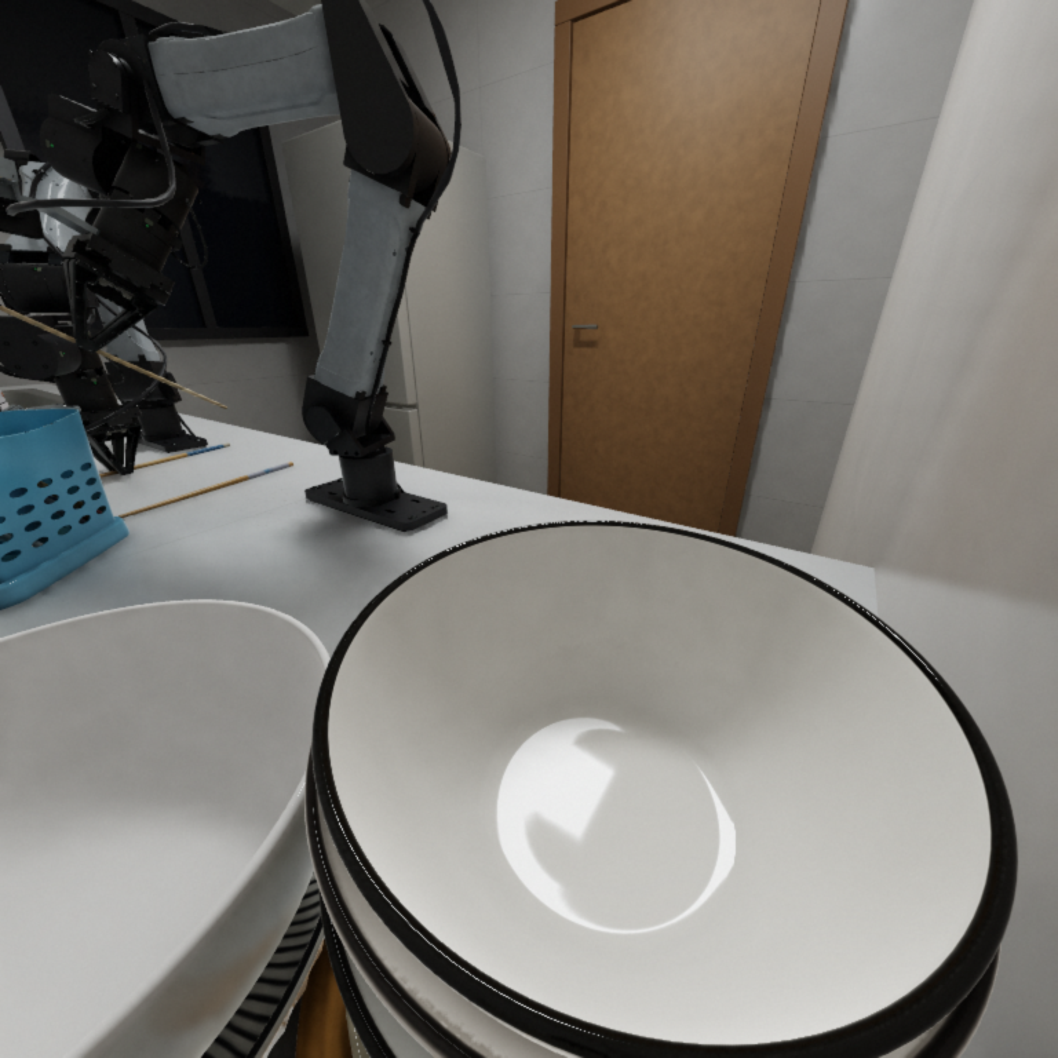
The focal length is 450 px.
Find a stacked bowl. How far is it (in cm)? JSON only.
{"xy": [645, 872], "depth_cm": 12.3}
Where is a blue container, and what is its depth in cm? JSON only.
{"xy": [15, 595], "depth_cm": 36.9}
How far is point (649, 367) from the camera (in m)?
1.921
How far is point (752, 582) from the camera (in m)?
0.153
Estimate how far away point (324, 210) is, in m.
1.811
